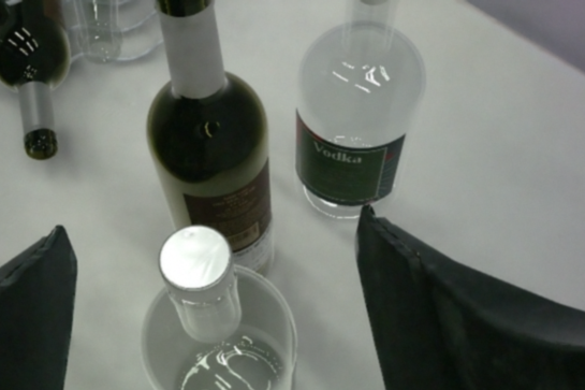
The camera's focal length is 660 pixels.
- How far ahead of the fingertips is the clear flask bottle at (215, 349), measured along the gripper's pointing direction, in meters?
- 0.060 meters
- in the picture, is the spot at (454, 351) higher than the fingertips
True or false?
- false
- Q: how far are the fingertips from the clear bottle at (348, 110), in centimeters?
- 31.4 centimeters
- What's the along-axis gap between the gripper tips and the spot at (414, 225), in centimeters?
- 22.6 centimeters
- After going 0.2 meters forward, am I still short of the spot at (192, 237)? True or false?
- false
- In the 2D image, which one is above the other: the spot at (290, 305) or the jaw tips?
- the jaw tips
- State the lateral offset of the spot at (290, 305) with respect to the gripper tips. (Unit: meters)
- right by 0.057 meters
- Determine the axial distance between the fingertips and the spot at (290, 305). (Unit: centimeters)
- 16.2 centimeters
